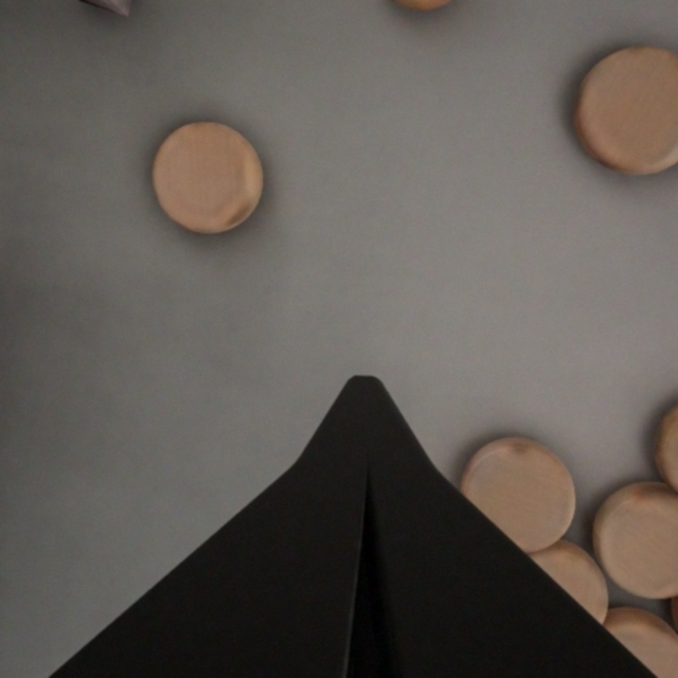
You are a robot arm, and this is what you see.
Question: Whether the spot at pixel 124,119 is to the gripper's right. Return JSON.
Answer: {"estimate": false}

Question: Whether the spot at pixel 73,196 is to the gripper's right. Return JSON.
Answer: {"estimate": false}

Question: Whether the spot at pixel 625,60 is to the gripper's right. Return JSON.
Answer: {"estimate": true}

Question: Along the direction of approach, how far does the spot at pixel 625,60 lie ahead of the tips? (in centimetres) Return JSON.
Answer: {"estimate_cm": 8.2}

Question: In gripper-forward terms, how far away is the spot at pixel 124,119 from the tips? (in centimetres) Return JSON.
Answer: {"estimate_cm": 10.0}

